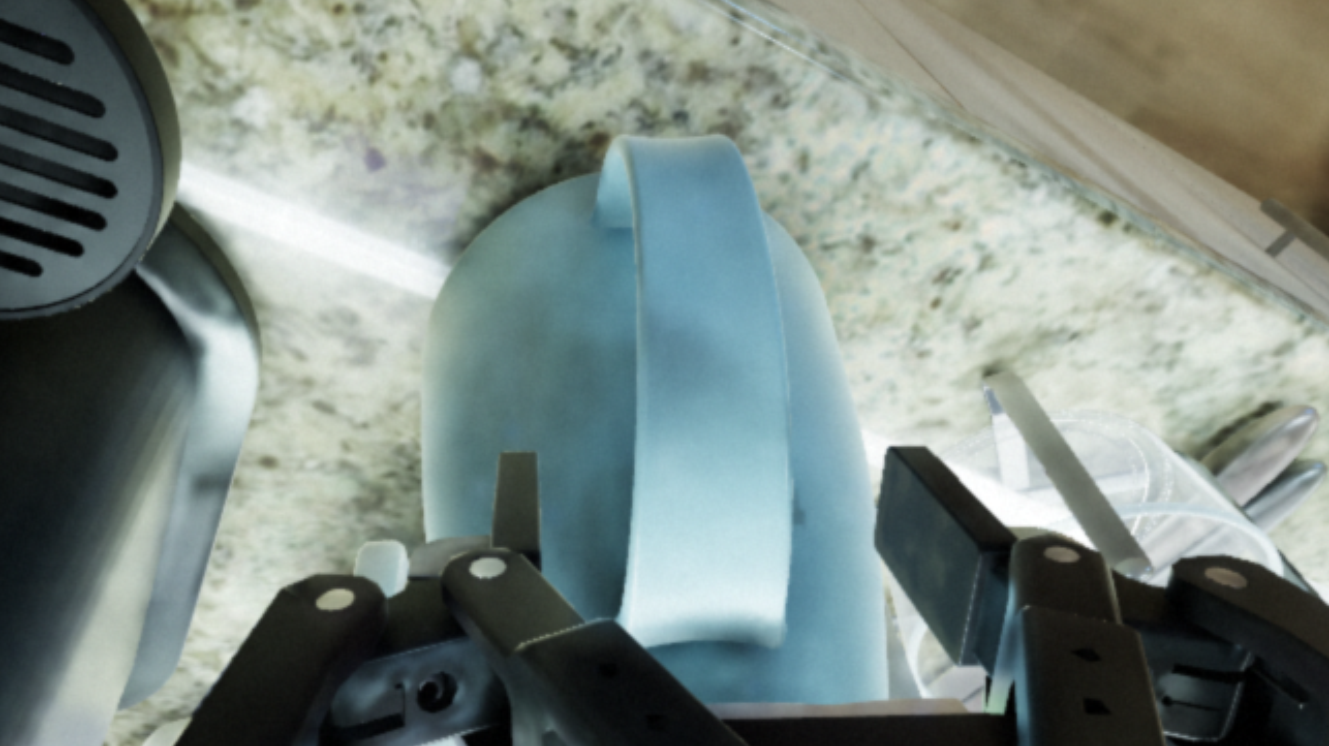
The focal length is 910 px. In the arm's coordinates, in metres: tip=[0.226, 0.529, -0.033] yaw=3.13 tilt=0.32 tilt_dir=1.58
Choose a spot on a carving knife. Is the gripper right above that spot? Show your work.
Carving knife: at (1241, 457)
Where the gripper would land: (667, 307)
Offset right in the image: about 0.228 m
Offset up in the image: about -0.102 m
Image right, in the arm's axes = (cos(yaw), sin(yaw)) = (cos(3.13), sin(3.13)) = (-1.000, 0.012)
Image up, in the arm's axes = (-sin(yaw), cos(yaw)) = (-0.012, -1.000)
Move = offset right * image right + offset up * image up = 0.228 * (-1.000, 0.012) + (-0.102) * (-0.012, -1.000) = (-0.227, 0.105) m
Goal = tip + move = (0.226, 0.529) + (-0.227, 0.105) = (-0.001, 0.634) m
Length of the move = sqrt((-0.227)^2 + 0.105^2) = 0.250 m
Lined up (within 0.02 m)? 0.250 >= 0.02, so no
